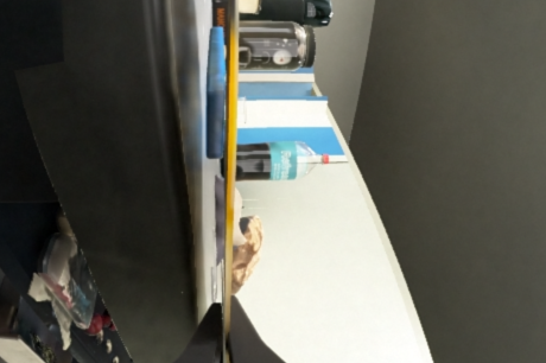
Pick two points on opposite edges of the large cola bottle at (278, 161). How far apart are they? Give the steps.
Actual span ≈ 11.2 cm
Opposite edges: (278, 141), (279, 180)
Span in pixels = √((279 - 278)² + (180 - 141)²) = 39 px
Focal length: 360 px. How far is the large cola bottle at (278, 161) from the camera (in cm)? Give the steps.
Distance from the camera = focal length × actual span / span in pixels = 360 × 11.2 / 39 = 103.4 cm
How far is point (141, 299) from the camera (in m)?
0.125
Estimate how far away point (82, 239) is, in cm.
10.2
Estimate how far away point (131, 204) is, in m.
0.093
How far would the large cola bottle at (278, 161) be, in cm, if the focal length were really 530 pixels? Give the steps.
Distance from the camera = focal length × actual span / span in pixels = 530 × 11.2 / 39 = 152.2 cm
